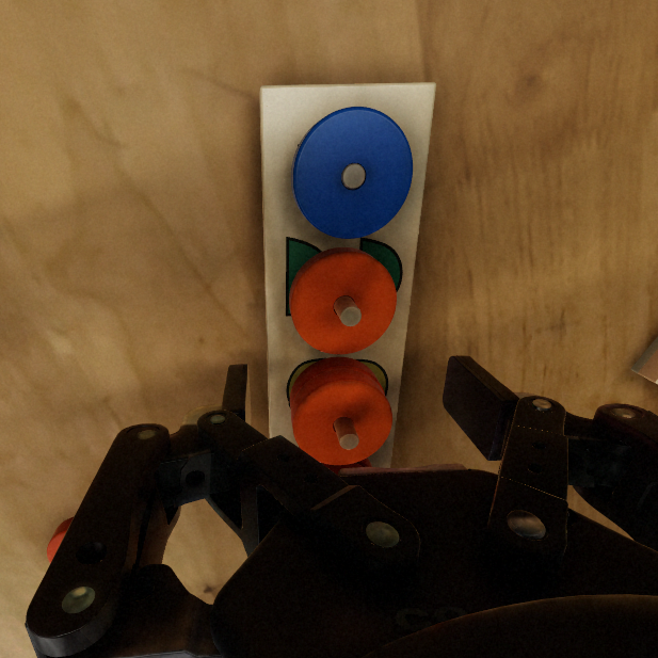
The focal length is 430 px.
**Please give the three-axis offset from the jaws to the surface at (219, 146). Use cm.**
The fingertips need to go 4.5 cm left, 8.0 cm up and 1.0 cm forward.

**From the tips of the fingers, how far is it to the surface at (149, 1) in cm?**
It's 13.5 cm.

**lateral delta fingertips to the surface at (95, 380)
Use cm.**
I'd say 10.1 cm left.

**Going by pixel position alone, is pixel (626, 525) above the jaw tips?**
No.

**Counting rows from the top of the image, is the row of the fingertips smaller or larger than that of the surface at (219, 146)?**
The row number is larger for the fingertips.

